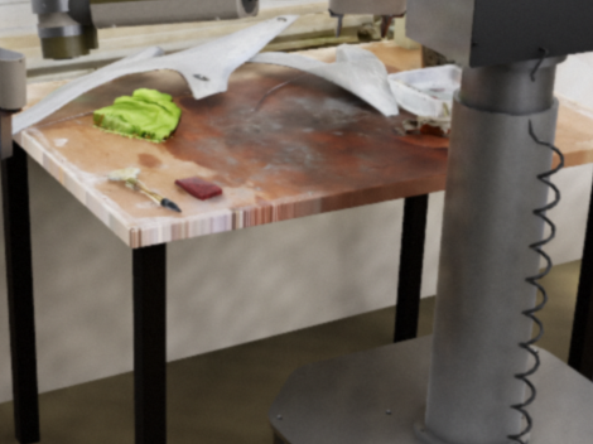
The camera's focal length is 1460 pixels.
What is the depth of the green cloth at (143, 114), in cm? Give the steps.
True size ≈ 13.9 cm
Opposite edges: (106, 107), (180, 121)
Size in the image = √((180 - 106)² + (121 - 107)²) = 75 px
Distance = focal length × true size / size in the image = 1460 × 13.9 / 75 = 270.6 cm
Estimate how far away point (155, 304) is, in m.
2.26
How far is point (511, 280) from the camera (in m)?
2.21
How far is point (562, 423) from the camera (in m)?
2.44
